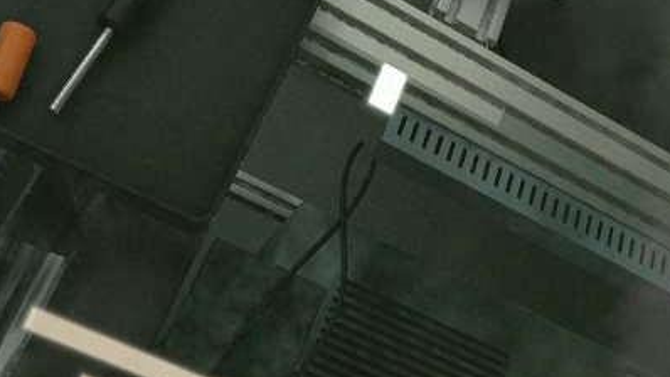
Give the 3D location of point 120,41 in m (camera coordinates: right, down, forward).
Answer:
(-0.143, -0.098, 0.467)

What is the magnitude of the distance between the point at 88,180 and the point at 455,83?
0.30 metres

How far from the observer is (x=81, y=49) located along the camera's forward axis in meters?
0.46

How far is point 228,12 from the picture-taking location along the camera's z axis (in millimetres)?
498

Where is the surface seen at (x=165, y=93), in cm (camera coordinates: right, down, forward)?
(-11.2, -6.3, 46.5)

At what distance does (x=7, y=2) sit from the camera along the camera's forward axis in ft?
1.48

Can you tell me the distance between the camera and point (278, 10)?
51.1 cm

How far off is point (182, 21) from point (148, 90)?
59 mm

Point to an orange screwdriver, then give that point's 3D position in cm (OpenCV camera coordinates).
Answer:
(0,58), at (-19.8, -7.7, 42.0)

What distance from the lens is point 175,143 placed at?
0.46 meters

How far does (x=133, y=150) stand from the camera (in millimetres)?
447

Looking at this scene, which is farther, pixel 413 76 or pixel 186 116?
pixel 413 76

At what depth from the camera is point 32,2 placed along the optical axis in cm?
45.7

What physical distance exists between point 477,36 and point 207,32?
23.2 centimetres

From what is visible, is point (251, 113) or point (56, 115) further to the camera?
point (251, 113)

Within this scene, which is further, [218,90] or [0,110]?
[218,90]

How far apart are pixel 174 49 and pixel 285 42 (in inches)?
3.13

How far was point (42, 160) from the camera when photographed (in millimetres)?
419
